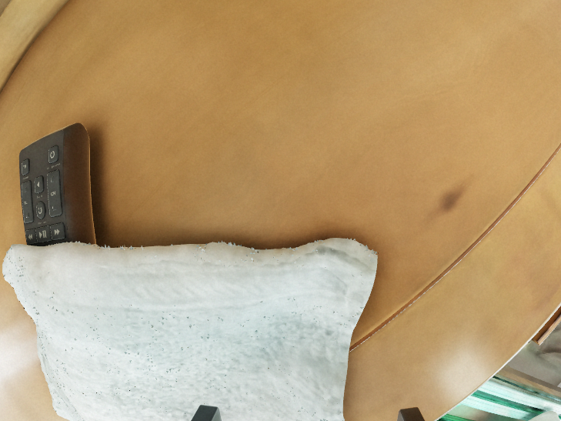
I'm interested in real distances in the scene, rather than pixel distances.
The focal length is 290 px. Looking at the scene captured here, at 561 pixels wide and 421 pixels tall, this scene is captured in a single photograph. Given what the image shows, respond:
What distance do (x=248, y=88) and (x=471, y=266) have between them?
0.439 feet

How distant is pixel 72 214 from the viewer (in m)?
0.11

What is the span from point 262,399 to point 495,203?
0.15 meters

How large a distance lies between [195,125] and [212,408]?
0.12 meters

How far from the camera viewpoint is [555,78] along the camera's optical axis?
0.332 feet

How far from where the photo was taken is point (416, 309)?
11.8cm

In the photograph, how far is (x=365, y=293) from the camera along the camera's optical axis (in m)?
0.10

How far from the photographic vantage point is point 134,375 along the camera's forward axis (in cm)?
10.6

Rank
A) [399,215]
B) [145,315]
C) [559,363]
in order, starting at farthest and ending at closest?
1. [559,363]
2. [399,215]
3. [145,315]

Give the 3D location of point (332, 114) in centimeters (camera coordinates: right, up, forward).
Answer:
(2.2, 4.2, 11.8)

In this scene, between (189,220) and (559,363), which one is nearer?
(189,220)

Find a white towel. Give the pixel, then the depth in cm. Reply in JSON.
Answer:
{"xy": [293, 325], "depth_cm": 12.0}

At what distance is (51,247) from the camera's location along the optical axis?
0.10m

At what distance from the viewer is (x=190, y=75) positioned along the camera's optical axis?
12.4cm

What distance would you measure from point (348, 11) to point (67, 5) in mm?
202

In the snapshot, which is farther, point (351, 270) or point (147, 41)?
point (147, 41)

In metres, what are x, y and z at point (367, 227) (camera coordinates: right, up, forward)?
(0.037, -0.007, 0.119)

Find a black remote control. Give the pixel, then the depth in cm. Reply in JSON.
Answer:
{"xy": [63, 162], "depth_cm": 10.5}

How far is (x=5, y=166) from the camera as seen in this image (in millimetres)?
144
